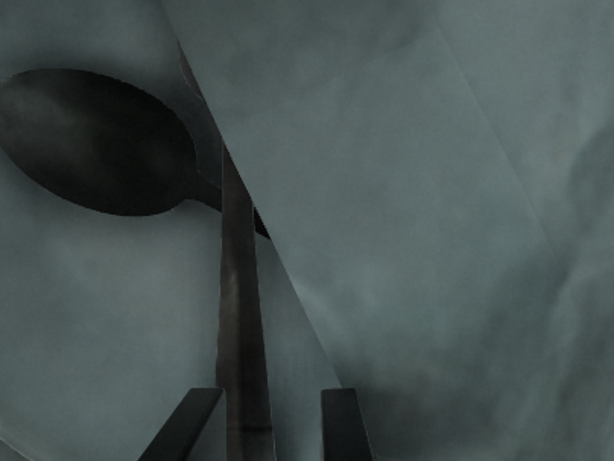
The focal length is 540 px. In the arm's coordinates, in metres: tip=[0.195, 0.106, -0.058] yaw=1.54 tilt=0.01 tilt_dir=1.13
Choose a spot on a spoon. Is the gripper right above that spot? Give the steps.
Spoon: at (105, 158)
Going straight down, the gripper lands at: (280, 382)
Gap right in the image ≈ -0.047 m
Gap up in the image ≈ 0.059 m
Image right, in the arm's axes = (cos(yaw), sin(yaw)) = (cos(1.54), sin(1.54)) = (0.031, 1.000)
Image up, in the arm's axes = (-sin(yaw), cos(yaw)) = (-1.000, 0.031)
Move = gap right × image right + gap up × image up = -0.047 × (0.031, 1.000) + 0.059 × (-1.000, 0.031) = (-0.060, -0.045) m
New position = tip + move = (0.195, 0.106) + (-0.060, -0.045) = (0.135, 0.061) m
Length of the move = √((-0.060)² + (-0.045)²) = 0.075 m
Lined up (within 0.02 m)? 0.075 ≥ 0.02, so no
